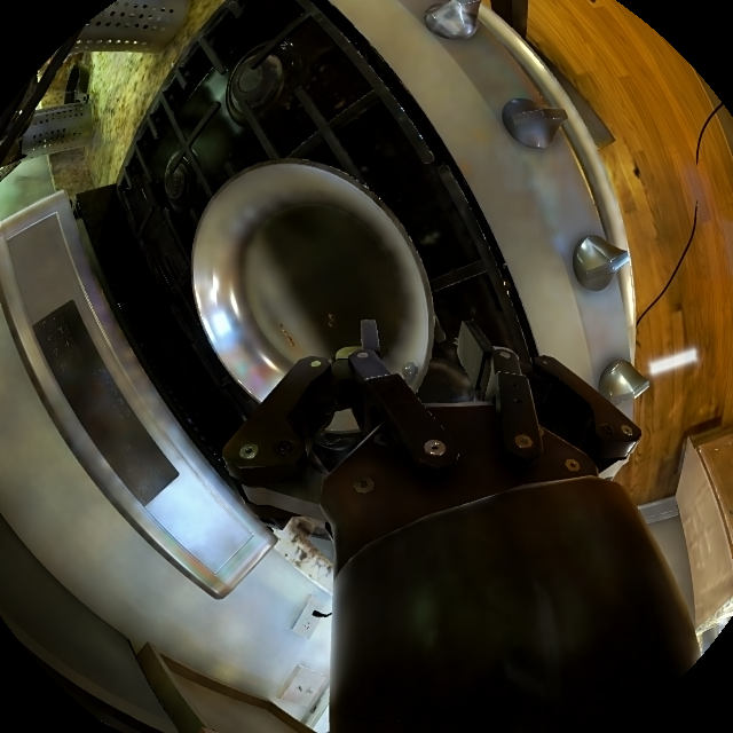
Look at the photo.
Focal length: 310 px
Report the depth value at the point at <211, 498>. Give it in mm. I'd estimate 413mm.
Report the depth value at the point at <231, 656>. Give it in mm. I'd estimate 428mm.
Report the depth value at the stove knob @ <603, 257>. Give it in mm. I'd estimate 176mm.
